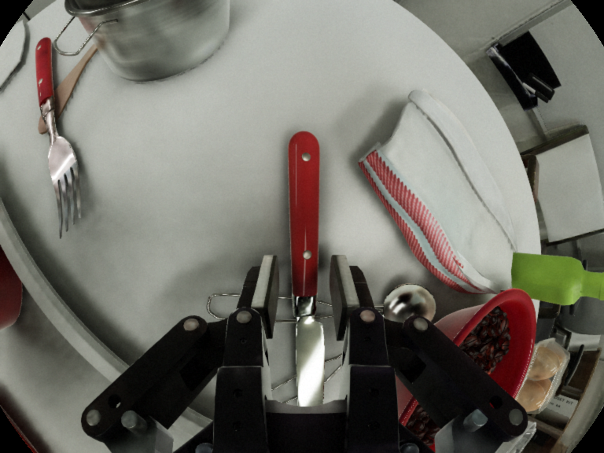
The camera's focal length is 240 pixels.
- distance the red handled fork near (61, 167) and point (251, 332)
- It comes to 14.7cm.
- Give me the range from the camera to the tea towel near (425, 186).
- The depth is 11.0cm.
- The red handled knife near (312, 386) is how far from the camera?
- 12.6cm.
